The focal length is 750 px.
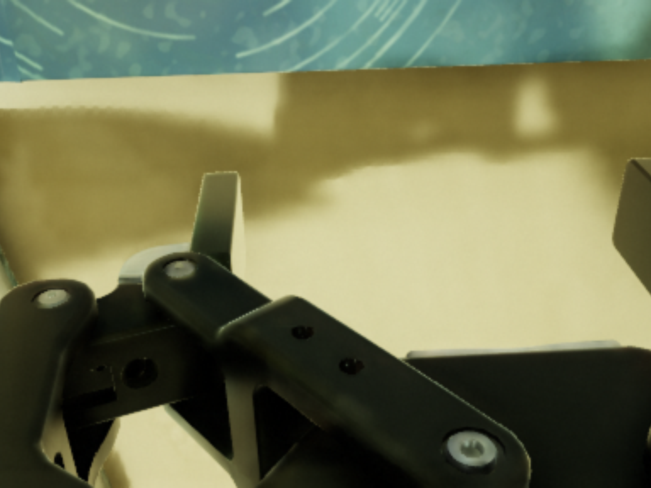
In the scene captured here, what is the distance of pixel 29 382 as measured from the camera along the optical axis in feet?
0.307

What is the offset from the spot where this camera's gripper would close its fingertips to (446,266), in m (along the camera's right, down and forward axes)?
(0.010, 0.020, 0.029)

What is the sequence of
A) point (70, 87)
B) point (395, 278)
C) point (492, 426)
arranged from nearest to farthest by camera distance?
point (492, 426)
point (70, 87)
point (395, 278)

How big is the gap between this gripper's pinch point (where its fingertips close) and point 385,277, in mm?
37

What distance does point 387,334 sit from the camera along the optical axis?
21.2cm

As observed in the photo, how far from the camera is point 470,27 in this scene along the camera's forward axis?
0.140m

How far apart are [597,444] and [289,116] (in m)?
0.113

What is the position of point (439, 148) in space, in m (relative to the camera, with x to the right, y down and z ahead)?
(0.028, -0.023, 0.185)

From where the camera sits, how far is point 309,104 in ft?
0.580

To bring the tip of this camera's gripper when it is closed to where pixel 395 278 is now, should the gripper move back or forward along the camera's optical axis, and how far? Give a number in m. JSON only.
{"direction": "forward", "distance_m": 0.029}

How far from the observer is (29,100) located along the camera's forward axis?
0.564 feet

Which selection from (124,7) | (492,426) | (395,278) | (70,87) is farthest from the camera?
(395,278)

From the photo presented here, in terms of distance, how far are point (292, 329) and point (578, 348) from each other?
0.040m

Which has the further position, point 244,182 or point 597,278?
point 597,278

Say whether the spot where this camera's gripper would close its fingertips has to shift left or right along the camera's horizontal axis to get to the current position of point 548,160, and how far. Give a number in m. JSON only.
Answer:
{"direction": "right", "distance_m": 0.033}

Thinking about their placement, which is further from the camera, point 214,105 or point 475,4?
point 214,105

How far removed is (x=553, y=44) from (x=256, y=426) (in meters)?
0.091

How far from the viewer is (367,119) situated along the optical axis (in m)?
0.180

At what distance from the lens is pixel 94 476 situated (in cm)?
11.2

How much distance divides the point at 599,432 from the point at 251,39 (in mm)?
90

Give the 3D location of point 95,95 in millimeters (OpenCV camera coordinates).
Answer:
(-53, -34, 172)

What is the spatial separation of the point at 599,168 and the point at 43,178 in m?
0.137

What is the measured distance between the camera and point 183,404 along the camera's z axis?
12.3 cm

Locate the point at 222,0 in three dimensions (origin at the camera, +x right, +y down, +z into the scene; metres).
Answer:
(-0.018, -0.043, 0.134)

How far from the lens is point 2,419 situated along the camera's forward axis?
88 millimetres

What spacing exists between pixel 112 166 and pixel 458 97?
0.276 ft

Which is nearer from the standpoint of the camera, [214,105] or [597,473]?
[597,473]
